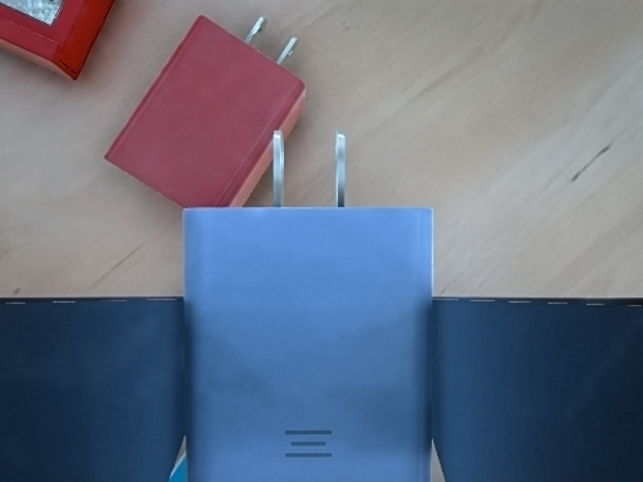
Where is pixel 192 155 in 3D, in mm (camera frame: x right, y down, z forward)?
(-39, -26, 119)

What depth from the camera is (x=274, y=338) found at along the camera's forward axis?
6.8cm

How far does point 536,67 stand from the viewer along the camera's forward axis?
0.162m

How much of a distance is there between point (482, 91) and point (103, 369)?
0.164 meters

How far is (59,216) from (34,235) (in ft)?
0.036

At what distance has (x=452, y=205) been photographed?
15.7 cm

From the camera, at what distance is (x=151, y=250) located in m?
0.147

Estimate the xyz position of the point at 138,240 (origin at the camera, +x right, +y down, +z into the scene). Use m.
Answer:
(-0.068, 0.000, 0.147)

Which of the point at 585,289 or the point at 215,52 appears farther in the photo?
the point at 585,289

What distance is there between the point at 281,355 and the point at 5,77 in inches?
6.10

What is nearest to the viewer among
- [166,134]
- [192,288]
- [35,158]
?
[192,288]

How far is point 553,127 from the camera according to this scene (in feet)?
0.531

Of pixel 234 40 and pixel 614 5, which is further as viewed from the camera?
pixel 614 5

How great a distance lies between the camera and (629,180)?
0.164 metres

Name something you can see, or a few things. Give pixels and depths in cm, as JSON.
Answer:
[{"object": "light blue charger", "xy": [298, 334], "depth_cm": 6.8}]

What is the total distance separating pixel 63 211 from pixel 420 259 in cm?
13.7

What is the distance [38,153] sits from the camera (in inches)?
5.68

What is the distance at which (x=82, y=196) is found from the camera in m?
0.145
